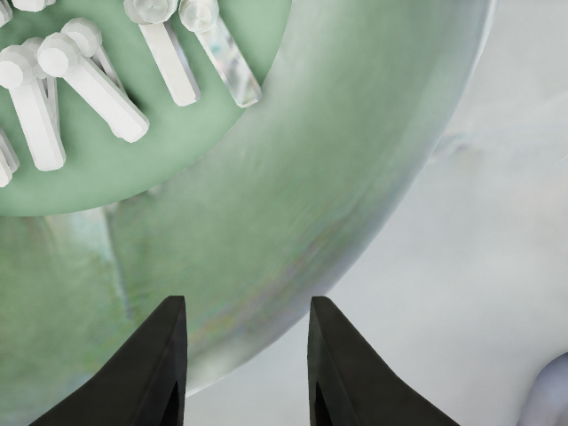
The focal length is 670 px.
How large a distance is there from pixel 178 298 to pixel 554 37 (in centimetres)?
22.0

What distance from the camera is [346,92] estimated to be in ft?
0.765

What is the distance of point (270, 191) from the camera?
10.00 inches

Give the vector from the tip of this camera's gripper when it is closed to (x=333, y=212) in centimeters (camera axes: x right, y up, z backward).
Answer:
(2.2, 2.0, -9.9)

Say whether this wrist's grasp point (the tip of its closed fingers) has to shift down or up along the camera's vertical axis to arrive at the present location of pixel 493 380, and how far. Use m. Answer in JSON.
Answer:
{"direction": "down", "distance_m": 0.069}

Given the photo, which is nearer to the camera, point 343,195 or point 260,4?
point 343,195

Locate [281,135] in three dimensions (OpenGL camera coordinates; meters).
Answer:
(-0.001, 0.030, -0.258)

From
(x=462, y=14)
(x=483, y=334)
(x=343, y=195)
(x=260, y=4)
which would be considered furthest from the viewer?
(x=483, y=334)

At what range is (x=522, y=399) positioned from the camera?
360 mm

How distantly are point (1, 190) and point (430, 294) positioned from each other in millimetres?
201

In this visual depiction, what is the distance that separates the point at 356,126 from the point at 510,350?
182mm

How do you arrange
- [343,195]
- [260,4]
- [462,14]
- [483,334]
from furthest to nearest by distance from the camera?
[483,334], [260,4], [343,195], [462,14]

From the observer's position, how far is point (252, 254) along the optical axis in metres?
0.242

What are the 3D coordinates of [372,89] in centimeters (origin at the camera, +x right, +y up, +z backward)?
(2.9, 4.0, -21.8)

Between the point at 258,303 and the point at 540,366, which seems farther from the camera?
the point at 540,366

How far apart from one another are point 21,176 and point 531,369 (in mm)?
268

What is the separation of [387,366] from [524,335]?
0.279 m

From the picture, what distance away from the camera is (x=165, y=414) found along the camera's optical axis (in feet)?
0.345

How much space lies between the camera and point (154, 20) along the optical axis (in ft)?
0.733

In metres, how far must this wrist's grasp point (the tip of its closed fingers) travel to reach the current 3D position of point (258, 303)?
0.106

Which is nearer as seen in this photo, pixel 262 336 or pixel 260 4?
pixel 262 336

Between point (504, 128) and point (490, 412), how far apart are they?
16.4 centimetres

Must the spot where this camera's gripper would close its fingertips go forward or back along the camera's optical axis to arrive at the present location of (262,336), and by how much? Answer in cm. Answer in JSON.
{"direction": "forward", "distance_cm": 10.0}

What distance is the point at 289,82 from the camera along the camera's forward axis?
0.258m

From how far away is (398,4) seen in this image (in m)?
0.206

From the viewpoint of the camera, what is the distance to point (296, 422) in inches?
14.01

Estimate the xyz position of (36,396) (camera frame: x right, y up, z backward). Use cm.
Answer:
(-8.2, -6.1, -22.2)
